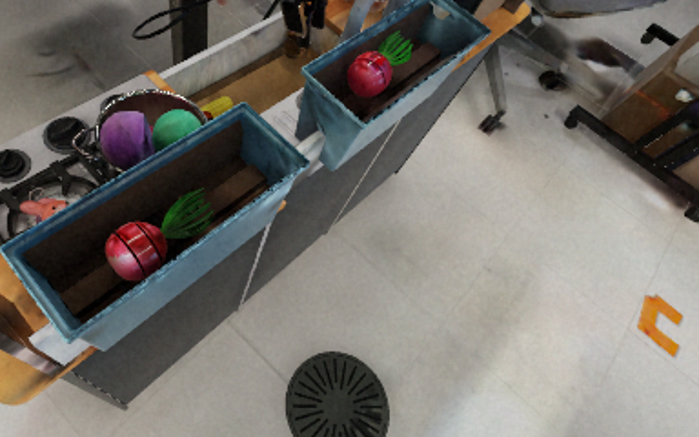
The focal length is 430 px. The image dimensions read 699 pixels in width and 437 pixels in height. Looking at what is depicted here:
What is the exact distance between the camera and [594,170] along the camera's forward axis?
67.35 inches

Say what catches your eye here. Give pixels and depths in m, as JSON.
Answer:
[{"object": "tap spout", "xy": [355, 19], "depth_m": 0.539}]

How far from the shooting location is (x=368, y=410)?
1.061 m

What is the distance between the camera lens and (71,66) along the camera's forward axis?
123.0 cm

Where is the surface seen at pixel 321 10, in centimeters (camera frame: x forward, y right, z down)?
(70.8, -5.3, -33.8)

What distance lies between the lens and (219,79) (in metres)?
0.756

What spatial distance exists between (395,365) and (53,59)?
53.98 inches

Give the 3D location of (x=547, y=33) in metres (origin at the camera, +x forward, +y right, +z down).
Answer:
(2.043, 0.790, -0.778)

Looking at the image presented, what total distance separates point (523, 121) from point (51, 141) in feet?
5.242

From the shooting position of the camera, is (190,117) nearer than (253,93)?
Yes

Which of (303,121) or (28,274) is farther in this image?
(303,121)

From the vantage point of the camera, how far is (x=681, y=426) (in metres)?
1.326

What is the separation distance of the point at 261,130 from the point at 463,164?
1196 mm

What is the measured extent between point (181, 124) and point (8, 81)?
3.736ft

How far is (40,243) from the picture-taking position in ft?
1.023

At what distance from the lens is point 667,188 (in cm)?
177.4

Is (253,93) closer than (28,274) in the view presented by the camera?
No

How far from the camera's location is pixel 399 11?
1.891ft
